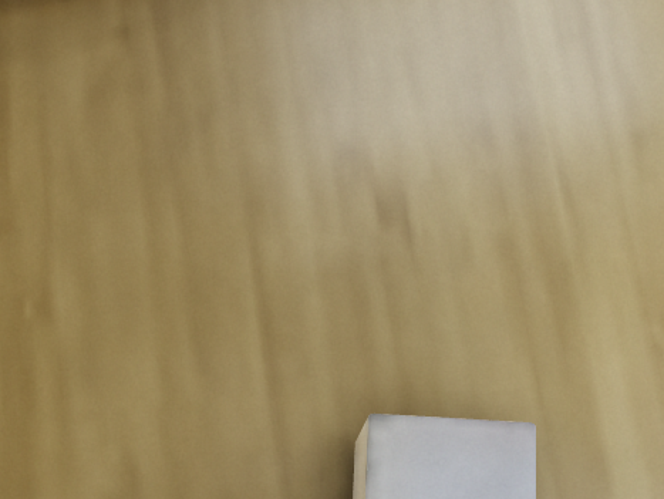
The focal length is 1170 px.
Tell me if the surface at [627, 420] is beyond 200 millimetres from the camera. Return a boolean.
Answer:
true
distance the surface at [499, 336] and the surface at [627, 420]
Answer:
35 millimetres
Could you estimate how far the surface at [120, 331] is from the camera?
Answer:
270 millimetres
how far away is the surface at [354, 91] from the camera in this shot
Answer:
293 millimetres
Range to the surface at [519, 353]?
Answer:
274 millimetres
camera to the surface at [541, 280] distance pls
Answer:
280 millimetres
